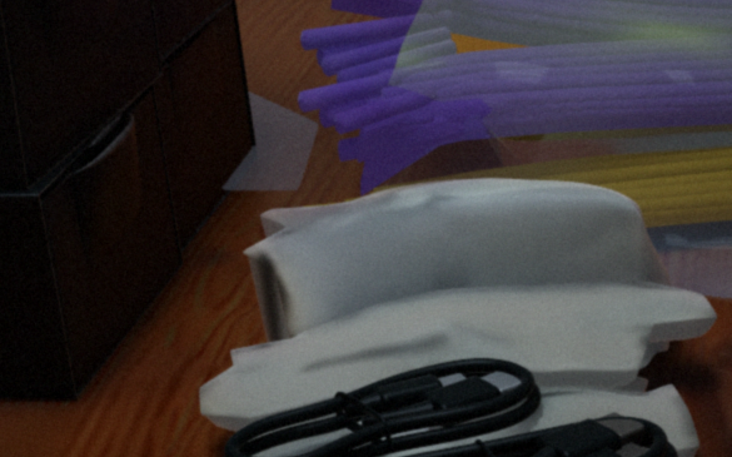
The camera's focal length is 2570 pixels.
Who's farther from the camera here, the point at x=247, y=104 or the point at x=54, y=337?
a) the point at x=54, y=337
b) the point at x=247, y=104
Answer:
b) the point at x=247, y=104
How far are the carton at x=75, y=26 and the box at x=5, y=353 from each other?
a) 12.9 centimeters
b) 9.2 centimeters
c) 6.5 centimeters
Answer:
b) 9.2 centimeters
If I'm looking through this camera, how far away is the point at x=120, y=405?
a) 120.4 centimeters
b) 40.5 centimeters
c) 69.8 centimeters
d) 23.5 centimeters
Answer:
c) 69.8 centimeters
Determine the distance from the point at x=53, y=209 to the point at x=54, y=337.
a) 3.5 centimeters
b) 7.3 centimeters
c) 1.7 centimeters
Answer:
a) 3.5 centimeters
Work out how far the point at x=158, y=184 is from the point at x=120, y=405.
a) 2.0 centimeters
b) 4.4 centimeters
c) 9.8 centimeters
d) 21.5 centimeters
Answer:
c) 9.8 centimeters
Along the viewing direction, how far away is the carton at x=75, y=26?
a) 47.0 centimeters
b) 71.1 centimeters
Answer:
b) 71.1 centimeters
